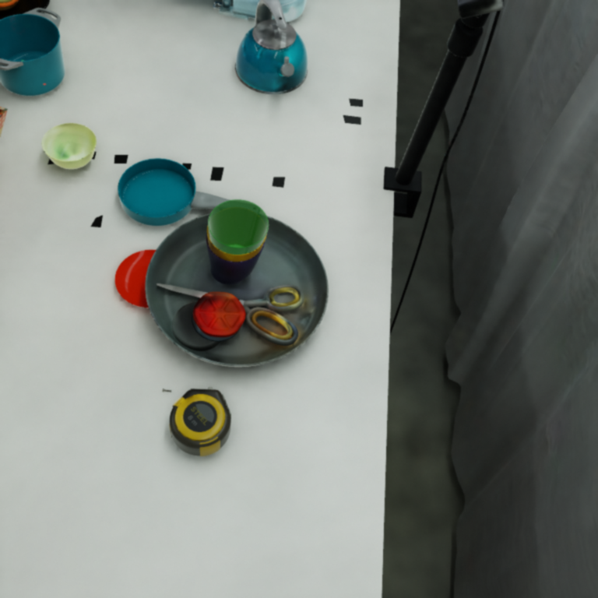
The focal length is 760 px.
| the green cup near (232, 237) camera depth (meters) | 1.054 |
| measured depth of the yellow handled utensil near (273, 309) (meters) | 1.044 |
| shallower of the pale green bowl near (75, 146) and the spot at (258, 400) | spot at (258, 400) |
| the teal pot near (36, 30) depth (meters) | 1.254 |
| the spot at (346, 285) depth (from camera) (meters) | 1.098 |
